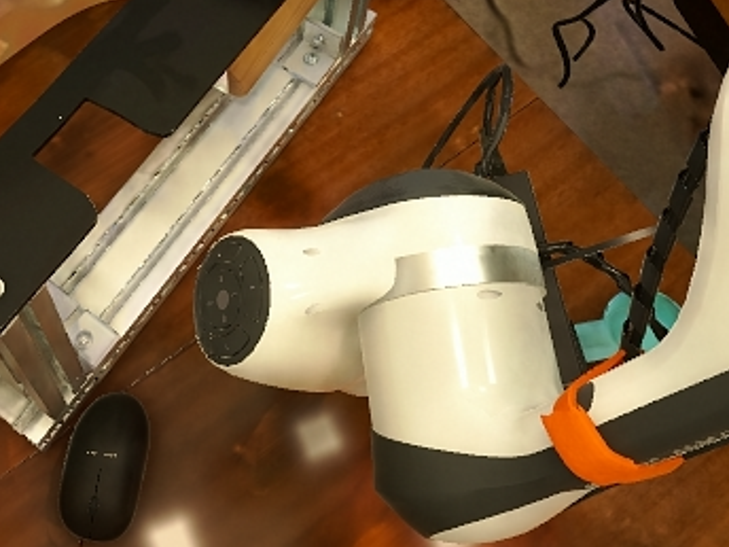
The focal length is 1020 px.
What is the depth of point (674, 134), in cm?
180.0
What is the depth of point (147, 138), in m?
0.91
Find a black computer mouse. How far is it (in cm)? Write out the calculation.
Pixel: (96, 469)
Edges: (89, 540), (120, 392)
Size in the image = √((120 - 89)² + (540 - 392)²) = 151 px
Real size ≈ 10.9 cm
Depth = focal length × real size / size in the image = 1020 × 10.9 / 151 = 73.6 cm
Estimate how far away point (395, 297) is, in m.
0.50
